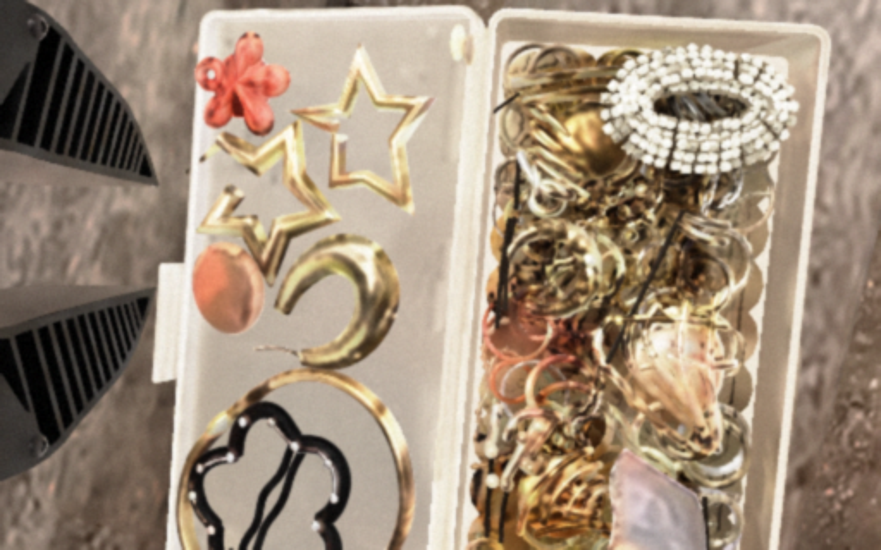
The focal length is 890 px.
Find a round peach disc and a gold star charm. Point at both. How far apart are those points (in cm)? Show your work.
Round peach disc: at (215, 281), depth ≈ 21.5 cm
Gold star charm: at (341, 177), depth ≈ 20.5 cm
Offset across the image ≈ 3.9 cm
Depth offset = 21.5 - 20.5 = 1.0 cm
Total distance = sqrt(offset across the image^2 + depth offset^2) = sqrt(3.9^2 + 1.0^2) = 4.0 cm
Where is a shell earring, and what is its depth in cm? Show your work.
Position in the image: (659, 334)
Edge pixels: (609, 377), (731, 368)
Size in the image = sqrt((731 - 609)^2 + (377 - 368)^2) = 122 px
Real size ≈ 2.7 cm
Distance from the camera = focal length * real size / size in the image = 890 * 2.7 / 122 = 19.7 cm
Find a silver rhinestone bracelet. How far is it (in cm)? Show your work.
Position in the image: (701, 145)
Edge pixels: (600, 102), (789, 114)
Size in the image = sqrt((789 - 600)^2 + (114 - 102)^2) = 189 px
Real size ≈ 4.0 cm
Distance from the camera = focal length * real size / size in the image = 890 * 4.0 / 189 = 18.8 cm
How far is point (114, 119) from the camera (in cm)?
16.2
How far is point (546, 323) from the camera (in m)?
0.216
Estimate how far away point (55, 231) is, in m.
0.233
